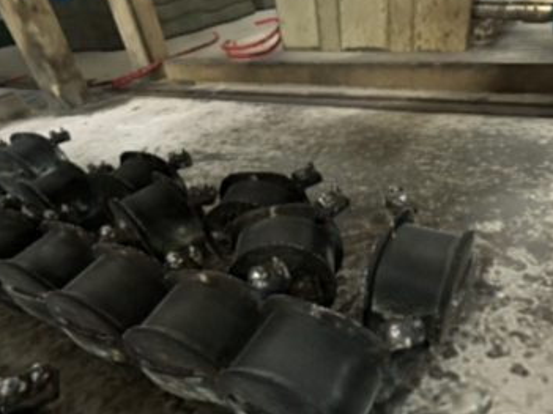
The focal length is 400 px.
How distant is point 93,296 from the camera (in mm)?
107

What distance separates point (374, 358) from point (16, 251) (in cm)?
12.4

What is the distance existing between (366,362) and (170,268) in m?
0.059

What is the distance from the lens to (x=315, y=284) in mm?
107

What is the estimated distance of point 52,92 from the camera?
0.426m

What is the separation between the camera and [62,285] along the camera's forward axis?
0.409 feet

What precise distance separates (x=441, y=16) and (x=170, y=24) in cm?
65.1

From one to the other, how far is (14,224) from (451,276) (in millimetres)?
143

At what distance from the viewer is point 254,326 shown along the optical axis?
0.307 ft

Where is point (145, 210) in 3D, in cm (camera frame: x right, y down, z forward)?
(-4.1, 0.4, 14.6)

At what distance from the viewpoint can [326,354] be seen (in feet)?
0.243

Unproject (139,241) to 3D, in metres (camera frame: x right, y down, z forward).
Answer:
(-0.043, 0.014, 0.144)

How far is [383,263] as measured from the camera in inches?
3.73

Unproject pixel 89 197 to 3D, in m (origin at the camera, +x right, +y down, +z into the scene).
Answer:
(-0.073, 0.000, 0.184)

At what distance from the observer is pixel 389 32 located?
1.066 feet

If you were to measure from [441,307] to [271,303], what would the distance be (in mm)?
39

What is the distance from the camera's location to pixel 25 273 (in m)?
0.122
